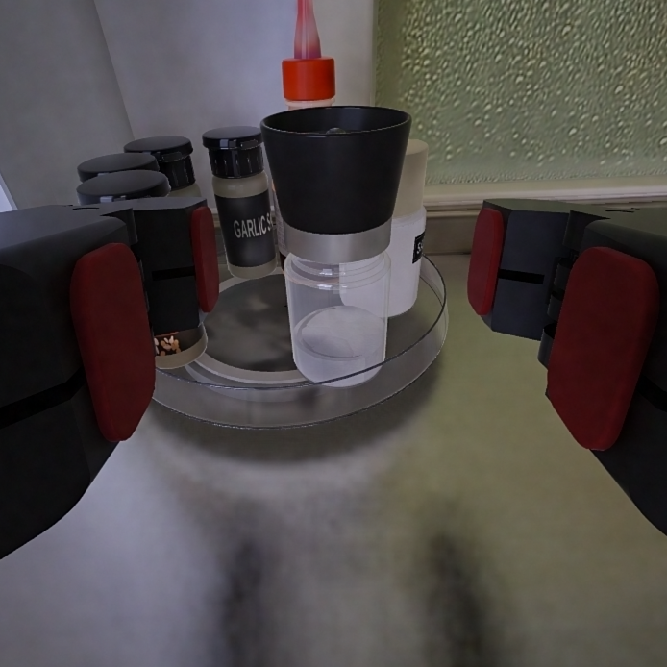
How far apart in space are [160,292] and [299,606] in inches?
4.94

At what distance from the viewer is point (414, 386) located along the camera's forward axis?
24.9 centimetres

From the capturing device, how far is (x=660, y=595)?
0.517ft

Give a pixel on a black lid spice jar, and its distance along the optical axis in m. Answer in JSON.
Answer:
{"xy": [248, 257], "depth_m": 0.309}

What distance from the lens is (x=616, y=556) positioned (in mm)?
169

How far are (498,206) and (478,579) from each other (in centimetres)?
13.9

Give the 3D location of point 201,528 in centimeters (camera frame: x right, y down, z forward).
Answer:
(-5.8, 8.6, 18.0)

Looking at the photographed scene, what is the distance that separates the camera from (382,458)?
208 millimetres

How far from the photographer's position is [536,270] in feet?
0.407

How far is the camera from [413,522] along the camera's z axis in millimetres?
182

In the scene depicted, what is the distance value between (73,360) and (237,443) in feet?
0.540

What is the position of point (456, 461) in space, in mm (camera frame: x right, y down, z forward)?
(60, 63, 206)

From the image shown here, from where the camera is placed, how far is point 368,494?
19.3 centimetres

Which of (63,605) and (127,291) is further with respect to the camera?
(63,605)

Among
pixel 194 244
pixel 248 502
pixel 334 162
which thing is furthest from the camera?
pixel 248 502

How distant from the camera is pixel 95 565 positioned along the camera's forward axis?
168mm

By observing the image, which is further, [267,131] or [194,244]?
[267,131]

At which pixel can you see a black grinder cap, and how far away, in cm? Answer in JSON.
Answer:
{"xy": [337, 168], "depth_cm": 15.3}

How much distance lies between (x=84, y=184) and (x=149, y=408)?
0.123 m
